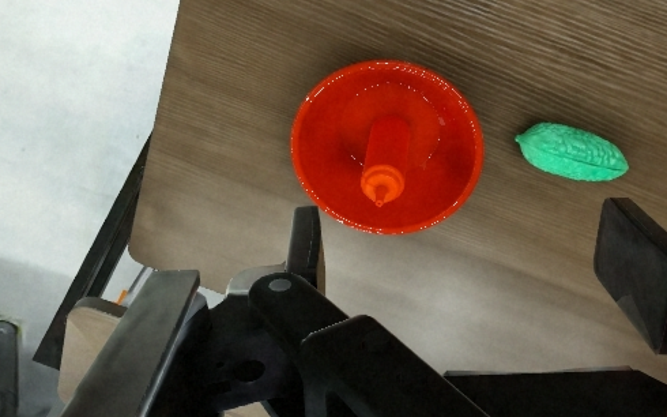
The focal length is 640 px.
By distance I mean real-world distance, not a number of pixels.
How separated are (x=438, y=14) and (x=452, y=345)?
1.174 feet

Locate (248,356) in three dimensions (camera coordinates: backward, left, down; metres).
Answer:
(-0.117, 0.015, 0.027)

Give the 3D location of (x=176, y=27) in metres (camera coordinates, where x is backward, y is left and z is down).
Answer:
(-0.554, 0.137, -0.158)

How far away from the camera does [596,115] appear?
0.536 metres

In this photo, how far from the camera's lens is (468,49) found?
52.4 cm

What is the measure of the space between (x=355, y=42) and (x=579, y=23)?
0.589 ft

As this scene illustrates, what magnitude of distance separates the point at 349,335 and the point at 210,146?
21.00 inches

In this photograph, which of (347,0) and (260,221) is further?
(260,221)

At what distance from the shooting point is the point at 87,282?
0.604m

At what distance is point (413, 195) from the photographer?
0.578 m

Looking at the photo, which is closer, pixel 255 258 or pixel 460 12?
pixel 460 12

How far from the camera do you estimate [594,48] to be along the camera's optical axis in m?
0.507

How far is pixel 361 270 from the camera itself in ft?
2.164

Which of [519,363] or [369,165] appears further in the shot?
[519,363]

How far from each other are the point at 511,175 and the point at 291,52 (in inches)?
8.87

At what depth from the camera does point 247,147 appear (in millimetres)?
605

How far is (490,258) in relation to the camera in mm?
627
